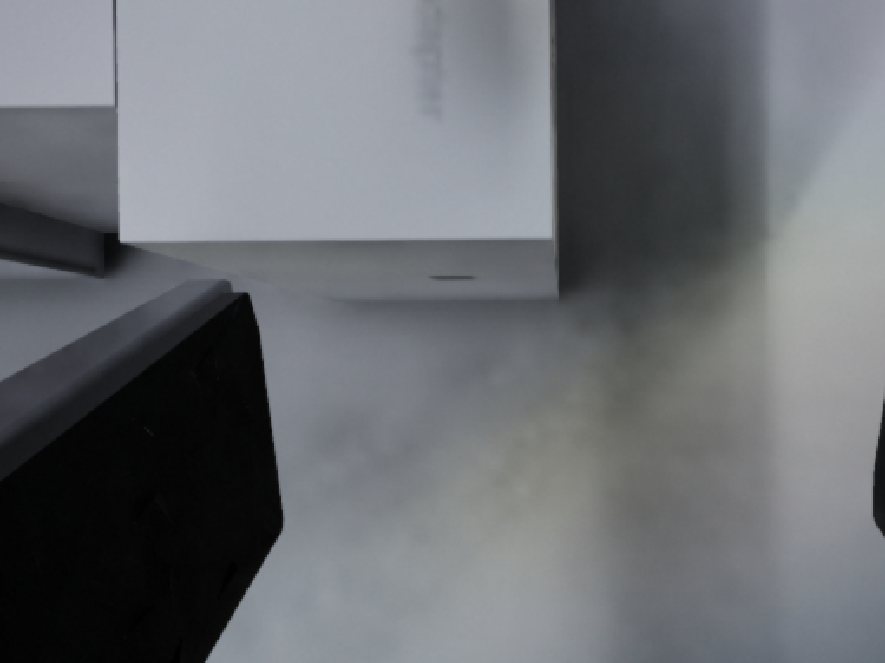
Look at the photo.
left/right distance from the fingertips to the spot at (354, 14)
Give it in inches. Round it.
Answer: 1 inch left
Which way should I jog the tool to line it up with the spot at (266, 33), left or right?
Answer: left
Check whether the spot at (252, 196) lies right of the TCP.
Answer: no
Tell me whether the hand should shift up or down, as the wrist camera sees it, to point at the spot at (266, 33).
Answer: up
